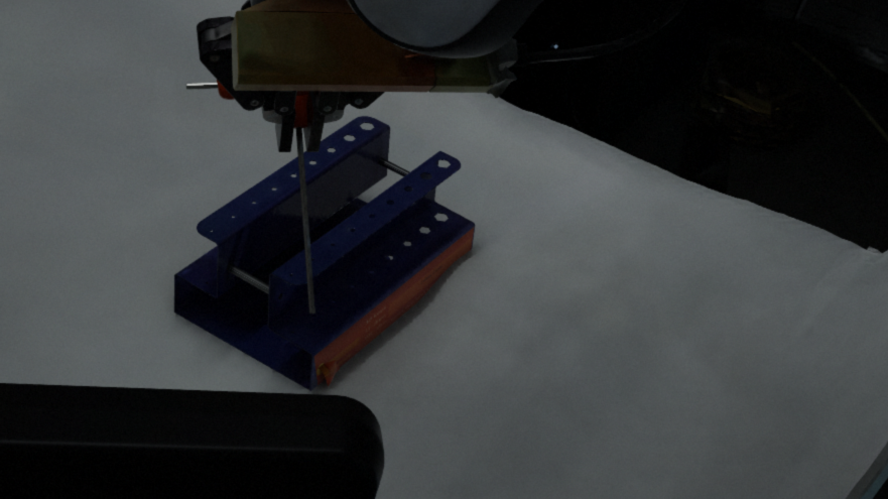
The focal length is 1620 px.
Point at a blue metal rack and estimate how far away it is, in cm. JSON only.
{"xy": [283, 336], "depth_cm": 107.5}
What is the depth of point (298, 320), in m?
1.090
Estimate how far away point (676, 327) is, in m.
1.177
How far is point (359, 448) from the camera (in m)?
0.464
